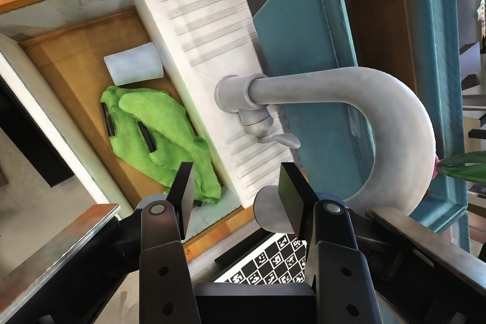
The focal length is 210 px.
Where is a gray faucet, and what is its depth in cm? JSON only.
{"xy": [403, 133], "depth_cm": 8.6}
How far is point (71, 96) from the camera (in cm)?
28.7
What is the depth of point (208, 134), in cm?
27.9
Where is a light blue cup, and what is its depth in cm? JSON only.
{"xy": [123, 65], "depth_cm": 27.5}
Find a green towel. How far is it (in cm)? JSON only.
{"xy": [165, 128], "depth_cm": 29.4}
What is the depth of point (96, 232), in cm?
6.8
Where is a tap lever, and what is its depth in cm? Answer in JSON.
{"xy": [260, 134], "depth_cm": 23.9}
